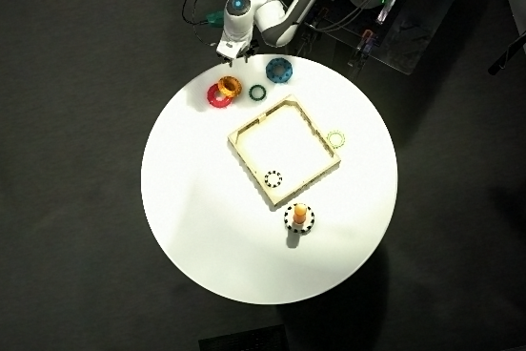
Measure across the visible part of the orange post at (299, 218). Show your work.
True size: about 10.4 cm
Edges: (284, 218), (314, 218)
Apparent size = 314 - 284 = 30 px
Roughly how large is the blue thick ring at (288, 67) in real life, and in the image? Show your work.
True size: about 9.8 cm
Edges: (269, 61), (288, 80)
Apparent size = sqrt((288 - 269)^2 + (80 - 61)^2) = 27 px
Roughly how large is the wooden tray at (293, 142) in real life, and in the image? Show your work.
True size: about 30.5 cm
Edges: (260, 113), (308, 184)
Apparent size = sqrt((308 - 260)^2 + (184 - 113)^2) = 86 px
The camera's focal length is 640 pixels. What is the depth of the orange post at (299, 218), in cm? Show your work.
Depth = focal length * true size / apparent size = 640 * 10.4 / 30 = 221.9 cm
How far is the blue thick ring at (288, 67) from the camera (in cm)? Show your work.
Depth = focal length * true size / apparent size = 640 * 9.8 / 27 = 232.3 cm
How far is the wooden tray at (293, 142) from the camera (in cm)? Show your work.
Depth = focal length * true size / apparent size = 640 * 30.5 / 86 = 227.0 cm
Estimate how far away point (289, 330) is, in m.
3.20
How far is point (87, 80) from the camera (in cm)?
350.6
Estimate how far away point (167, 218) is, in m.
2.26
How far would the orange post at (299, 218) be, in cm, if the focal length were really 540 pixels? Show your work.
Depth = focal length * true size / apparent size = 540 * 10.4 / 30 = 187.2 cm
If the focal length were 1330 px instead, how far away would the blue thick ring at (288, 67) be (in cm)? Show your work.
Depth = focal length * true size / apparent size = 1330 * 9.8 / 27 = 482.7 cm
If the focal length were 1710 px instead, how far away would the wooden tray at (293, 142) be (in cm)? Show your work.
Depth = focal length * true size / apparent size = 1710 * 30.5 / 86 = 606.5 cm
